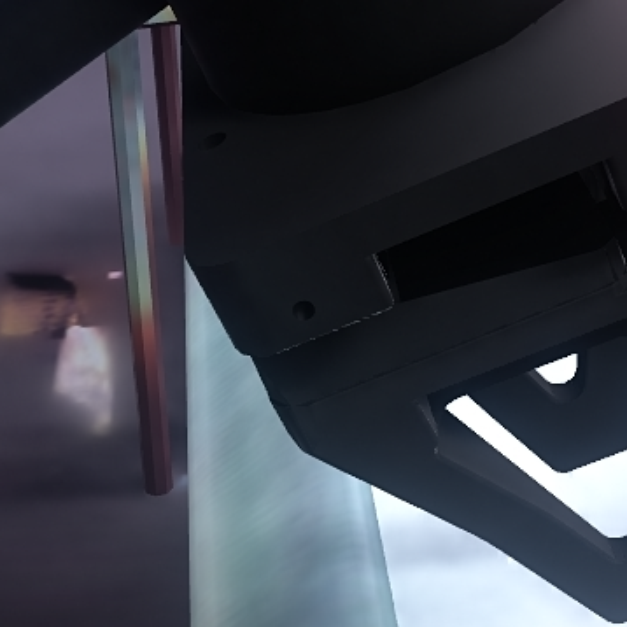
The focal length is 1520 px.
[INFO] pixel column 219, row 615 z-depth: 341 millimetres
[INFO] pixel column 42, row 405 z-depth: 1784 millimetres
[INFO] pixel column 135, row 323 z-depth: 1525 millimetres
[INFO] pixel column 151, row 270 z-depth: 1502 millimetres
